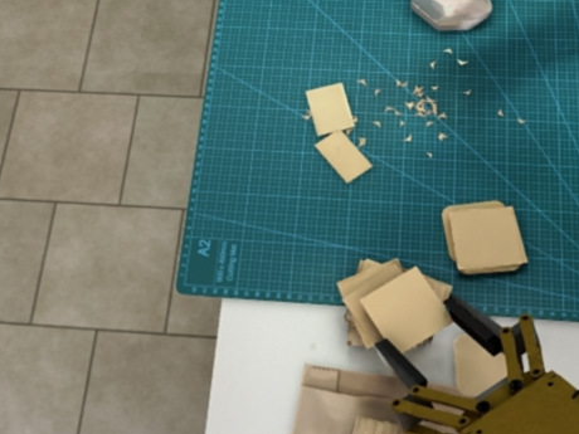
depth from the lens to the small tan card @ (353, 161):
90.7 centimetres
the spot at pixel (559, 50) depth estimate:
95.3 centimetres
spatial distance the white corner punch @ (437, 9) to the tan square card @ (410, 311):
34.3 centimetres
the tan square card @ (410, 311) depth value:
78.4 centimetres
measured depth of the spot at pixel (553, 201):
87.9 centimetres
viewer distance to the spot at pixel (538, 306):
83.4 centimetres
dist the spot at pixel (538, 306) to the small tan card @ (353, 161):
22.6 centimetres
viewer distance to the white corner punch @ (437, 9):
95.1 centimetres
